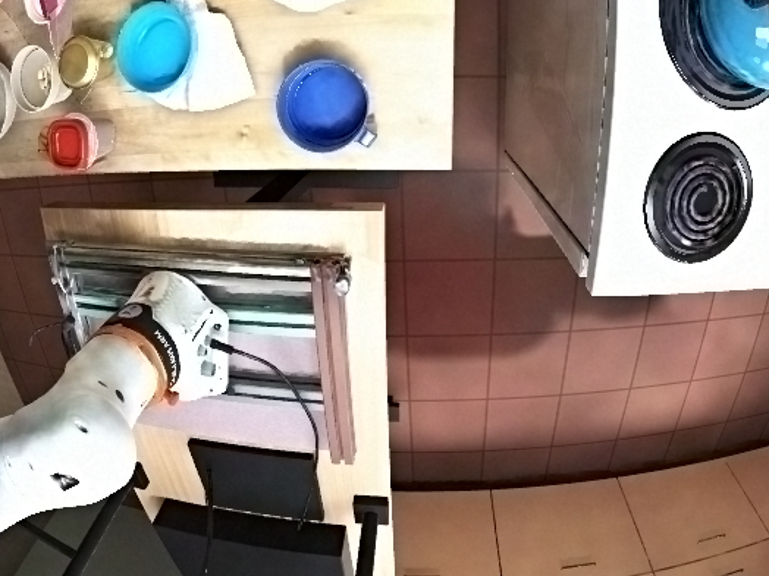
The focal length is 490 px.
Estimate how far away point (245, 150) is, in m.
0.593
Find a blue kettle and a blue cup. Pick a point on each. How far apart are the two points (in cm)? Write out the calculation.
Blue kettle: pixel (749, 46), depth ≈ 45.2 cm
Blue cup: pixel (320, 101), depth ≈ 57.0 cm
Offset across the image ≈ 50.4 cm
Depth offset = 57.0 - 45.2 = 11.8 cm
Total distance = sqrt(offset across the image^2 + depth offset^2) = sqrt(50.4^2 + 11.8^2) = 51.8 cm
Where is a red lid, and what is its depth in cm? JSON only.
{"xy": [68, 132], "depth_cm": 49.5}
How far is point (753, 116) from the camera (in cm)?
57.8
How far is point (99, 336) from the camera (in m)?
0.490
